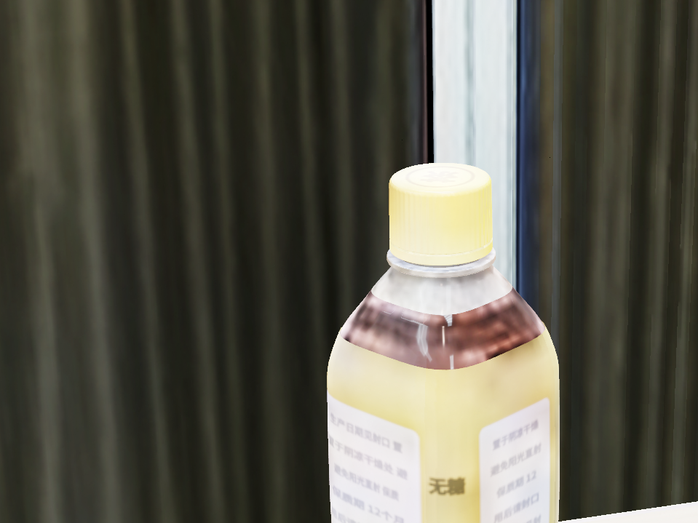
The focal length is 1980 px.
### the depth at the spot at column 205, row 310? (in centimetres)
Approximately 114.3cm.

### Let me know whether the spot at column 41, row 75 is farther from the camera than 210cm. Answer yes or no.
No.

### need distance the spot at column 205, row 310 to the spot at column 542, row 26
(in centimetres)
Approximately 25.2cm.

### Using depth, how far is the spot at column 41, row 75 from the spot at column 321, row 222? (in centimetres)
Approximately 18.8cm.

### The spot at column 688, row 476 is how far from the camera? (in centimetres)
Approximately 116.1cm.

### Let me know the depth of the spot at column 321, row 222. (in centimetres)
Approximately 114.9cm.

